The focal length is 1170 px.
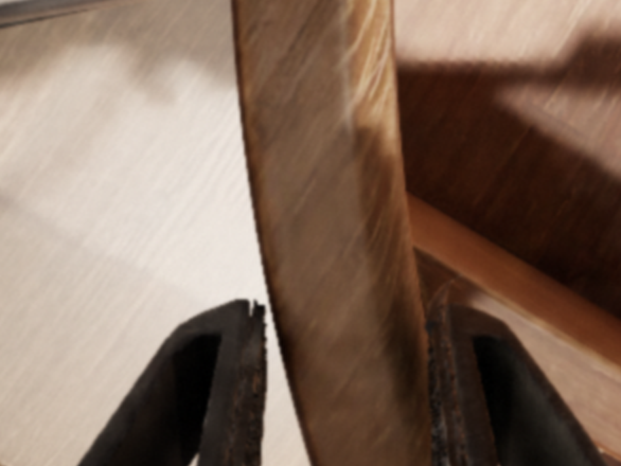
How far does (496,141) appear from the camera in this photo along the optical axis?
224 mm

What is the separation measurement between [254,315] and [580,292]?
0.402ft

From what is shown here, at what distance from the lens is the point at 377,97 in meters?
0.122

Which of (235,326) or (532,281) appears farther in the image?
(532,281)

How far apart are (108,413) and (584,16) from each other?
1.870ft

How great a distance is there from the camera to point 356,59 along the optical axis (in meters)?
0.119

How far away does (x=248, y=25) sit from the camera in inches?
4.67

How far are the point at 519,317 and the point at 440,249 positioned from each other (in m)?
0.017

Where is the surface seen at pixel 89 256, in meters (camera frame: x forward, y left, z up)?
(0.720, 0.134, -0.014)

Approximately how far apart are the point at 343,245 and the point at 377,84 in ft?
0.056

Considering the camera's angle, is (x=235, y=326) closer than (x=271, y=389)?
Yes

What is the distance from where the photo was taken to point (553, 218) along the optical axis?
0.227m

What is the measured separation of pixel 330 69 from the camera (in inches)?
4.70

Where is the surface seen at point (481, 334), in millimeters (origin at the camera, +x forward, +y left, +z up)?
(115, -17, -10)

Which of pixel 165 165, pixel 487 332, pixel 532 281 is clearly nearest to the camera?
pixel 487 332

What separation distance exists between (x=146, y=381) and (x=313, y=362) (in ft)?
0.077

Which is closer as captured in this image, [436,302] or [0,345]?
[436,302]

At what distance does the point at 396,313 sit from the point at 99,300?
0.617 metres

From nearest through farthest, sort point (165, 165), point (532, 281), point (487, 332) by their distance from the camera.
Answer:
point (487, 332)
point (532, 281)
point (165, 165)

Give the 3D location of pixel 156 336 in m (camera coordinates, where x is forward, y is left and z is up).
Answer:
(0.729, 0.095, -0.064)

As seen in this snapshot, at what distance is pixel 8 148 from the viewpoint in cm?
70.9

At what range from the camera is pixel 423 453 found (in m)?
0.128

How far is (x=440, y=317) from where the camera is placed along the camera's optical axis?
0.393 feet
